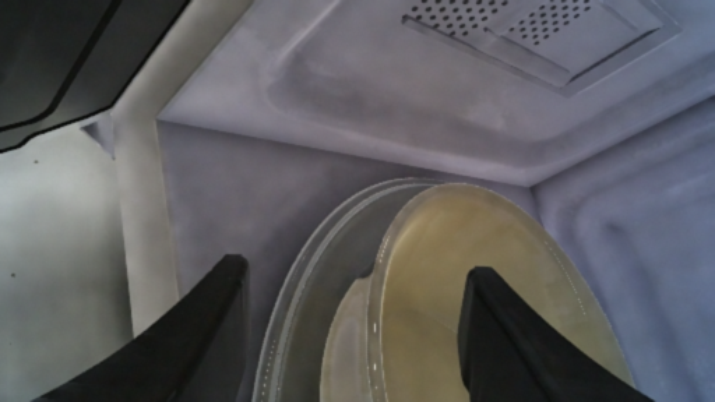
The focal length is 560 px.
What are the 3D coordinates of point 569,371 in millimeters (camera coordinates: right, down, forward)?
(32, 26, 85)

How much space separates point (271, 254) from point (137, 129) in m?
0.064

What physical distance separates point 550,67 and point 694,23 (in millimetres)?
60

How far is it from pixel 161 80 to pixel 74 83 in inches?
1.13

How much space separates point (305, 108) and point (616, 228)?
21.5cm

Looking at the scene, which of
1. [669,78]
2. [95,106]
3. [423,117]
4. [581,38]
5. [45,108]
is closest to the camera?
[45,108]

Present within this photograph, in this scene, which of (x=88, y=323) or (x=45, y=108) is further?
(x=88, y=323)

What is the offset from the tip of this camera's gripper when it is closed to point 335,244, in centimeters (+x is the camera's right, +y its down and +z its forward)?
(-0.8, -0.5, 8.2)

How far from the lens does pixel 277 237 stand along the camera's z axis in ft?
0.680

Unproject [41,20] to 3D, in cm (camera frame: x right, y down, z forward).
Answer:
(-6.9, -4.0, 12.3)

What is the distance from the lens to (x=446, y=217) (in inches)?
7.13

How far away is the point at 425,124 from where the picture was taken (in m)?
0.248

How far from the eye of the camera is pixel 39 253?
0.632 ft

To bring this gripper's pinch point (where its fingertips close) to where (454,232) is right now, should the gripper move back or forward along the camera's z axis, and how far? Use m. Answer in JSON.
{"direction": "forward", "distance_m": 0.067}

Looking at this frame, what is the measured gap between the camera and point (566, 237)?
1.104 feet

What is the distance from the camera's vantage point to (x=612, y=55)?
0.235 metres

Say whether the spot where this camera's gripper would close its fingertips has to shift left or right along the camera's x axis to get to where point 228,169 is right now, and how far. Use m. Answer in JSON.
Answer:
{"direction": "left", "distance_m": 0.045}

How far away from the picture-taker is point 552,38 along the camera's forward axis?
0.213m

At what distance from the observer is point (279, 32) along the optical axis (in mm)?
159

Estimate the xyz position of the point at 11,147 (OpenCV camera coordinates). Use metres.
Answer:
(-0.108, -0.017, 0.174)

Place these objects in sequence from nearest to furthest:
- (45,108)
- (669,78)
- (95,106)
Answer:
(45,108) → (95,106) → (669,78)

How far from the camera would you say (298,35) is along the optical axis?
0.534 feet

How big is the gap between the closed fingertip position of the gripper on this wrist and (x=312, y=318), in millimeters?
67

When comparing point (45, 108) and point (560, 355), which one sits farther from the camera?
point (45, 108)

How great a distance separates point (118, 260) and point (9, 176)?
47 millimetres

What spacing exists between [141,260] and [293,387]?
64 mm

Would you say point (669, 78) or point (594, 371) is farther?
point (669, 78)
